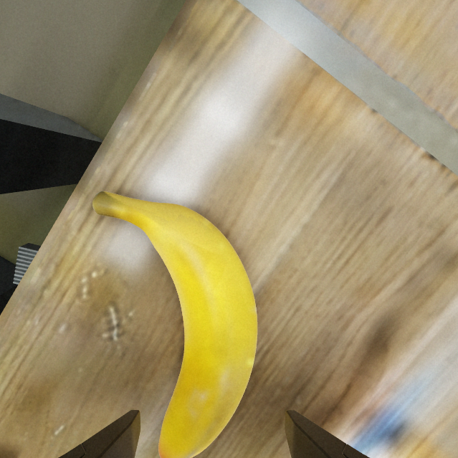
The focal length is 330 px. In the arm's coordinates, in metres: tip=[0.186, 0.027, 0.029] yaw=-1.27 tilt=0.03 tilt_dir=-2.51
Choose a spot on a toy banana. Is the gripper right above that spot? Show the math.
Toy banana: at (216, 387)
Going straight down, the gripper lands at: (212, 392)
Error right in the image ≈ 0.002 m
Error up in the image ≈ 0.003 m
Image right, in the arm's axes = (cos(yaw), sin(yaw)) = (cos(-1.27), sin(-1.27)) = (0.296, -0.955)
Image up, in the arm's axes = (-sin(yaw), cos(yaw)) = (0.955, 0.296)
Move = error right * image right + error up * image up = 0.002 * (0.296, -0.955) + 0.003 * (0.955, 0.296) = (0.003, -0.001) m
Goal = tip + move = (0.186, 0.027) + (0.003, -0.001) = (0.189, 0.026) m
Distance to move = sqrt(0.003^2 + (-0.001)^2) = 0.003 m
Lined up (within 0.02 m)? 0.003 < 0.02, so yes
